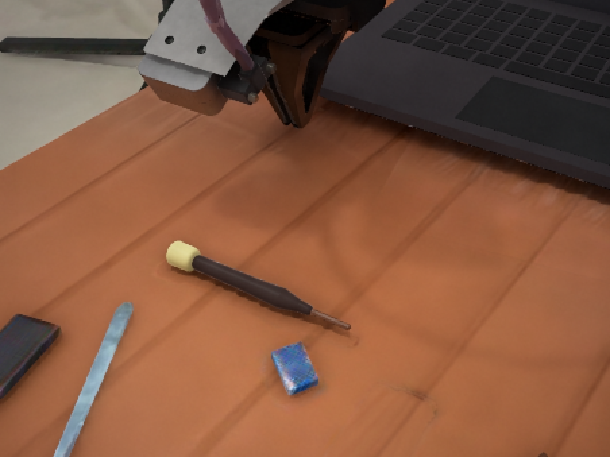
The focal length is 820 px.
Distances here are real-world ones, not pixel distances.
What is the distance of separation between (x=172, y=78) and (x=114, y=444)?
0.17m

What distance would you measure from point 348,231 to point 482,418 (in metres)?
0.13

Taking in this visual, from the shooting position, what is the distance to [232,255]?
42.8 centimetres

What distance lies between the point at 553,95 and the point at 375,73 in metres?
0.11

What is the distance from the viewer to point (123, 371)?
0.37 metres

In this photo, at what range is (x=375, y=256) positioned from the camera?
0.43m

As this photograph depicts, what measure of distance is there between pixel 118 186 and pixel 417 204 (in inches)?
6.78

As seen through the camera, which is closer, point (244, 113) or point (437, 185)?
point (437, 185)

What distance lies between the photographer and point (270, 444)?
33.8 centimetres

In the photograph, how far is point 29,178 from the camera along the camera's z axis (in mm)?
481

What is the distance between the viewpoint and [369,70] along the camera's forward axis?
0.54 meters

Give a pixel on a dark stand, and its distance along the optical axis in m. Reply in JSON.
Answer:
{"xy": [41, 46], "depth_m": 1.509}

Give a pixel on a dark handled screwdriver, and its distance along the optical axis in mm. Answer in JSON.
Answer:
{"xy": [277, 294], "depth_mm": 391}

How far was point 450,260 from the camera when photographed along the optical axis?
42.4cm

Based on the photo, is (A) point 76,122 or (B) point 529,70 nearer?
(B) point 529,70

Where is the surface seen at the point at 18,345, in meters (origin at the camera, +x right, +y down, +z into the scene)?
(-0.130, 0.053, 0.373)

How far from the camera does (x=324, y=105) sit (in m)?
0.54

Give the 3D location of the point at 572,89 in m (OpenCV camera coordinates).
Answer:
(0.170, -0.088, 0.519)
